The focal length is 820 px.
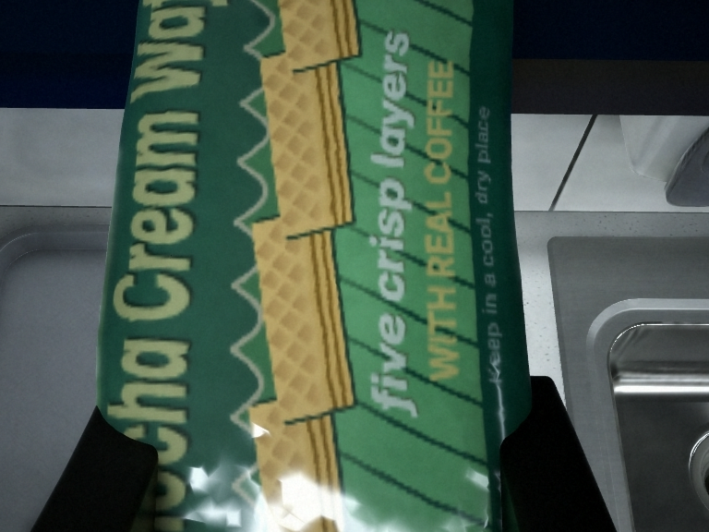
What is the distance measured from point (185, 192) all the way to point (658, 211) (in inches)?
35.37

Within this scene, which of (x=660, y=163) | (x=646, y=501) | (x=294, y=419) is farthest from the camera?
(x=646, y=501)

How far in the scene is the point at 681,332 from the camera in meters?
0.862

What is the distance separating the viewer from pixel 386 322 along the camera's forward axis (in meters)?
0.069

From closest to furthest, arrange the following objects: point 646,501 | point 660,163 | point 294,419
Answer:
point 294,419
point 660,163
point 646,501

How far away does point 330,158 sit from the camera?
0.236 feet

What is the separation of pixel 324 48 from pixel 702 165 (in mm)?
617

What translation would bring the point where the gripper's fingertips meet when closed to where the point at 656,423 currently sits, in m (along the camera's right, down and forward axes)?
(0.345, 0.159, 0.841)

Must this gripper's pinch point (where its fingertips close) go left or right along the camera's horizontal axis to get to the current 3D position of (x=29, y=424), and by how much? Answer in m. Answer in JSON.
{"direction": "left", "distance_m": 0.309}

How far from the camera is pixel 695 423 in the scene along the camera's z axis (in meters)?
0.928

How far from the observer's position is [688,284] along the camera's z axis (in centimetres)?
86.0

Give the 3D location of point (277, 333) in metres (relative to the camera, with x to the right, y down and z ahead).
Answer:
(-0.006, 0.006, 0.068)

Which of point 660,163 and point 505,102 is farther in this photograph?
point 660,163

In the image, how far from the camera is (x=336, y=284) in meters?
0.069

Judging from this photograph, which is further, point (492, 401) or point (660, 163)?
point (660, 163)

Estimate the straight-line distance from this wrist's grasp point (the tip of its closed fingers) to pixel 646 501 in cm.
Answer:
89.3

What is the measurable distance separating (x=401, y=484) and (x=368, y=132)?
0.100ft

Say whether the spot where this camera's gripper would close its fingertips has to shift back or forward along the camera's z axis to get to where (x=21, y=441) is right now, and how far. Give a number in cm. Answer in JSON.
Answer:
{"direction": "forward", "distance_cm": 68.6}

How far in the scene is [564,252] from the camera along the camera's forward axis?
2.870ft

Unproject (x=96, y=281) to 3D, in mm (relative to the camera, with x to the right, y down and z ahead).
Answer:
(-269, 16, 847)

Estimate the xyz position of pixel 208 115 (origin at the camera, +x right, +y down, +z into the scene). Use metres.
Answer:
(-0.013, -0.013, 0.073)

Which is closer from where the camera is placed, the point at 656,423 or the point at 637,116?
the point at 637,116

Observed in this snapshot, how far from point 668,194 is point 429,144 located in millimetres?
645

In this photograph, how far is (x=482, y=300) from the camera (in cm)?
7.1

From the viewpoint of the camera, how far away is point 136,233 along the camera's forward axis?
0.238 feet
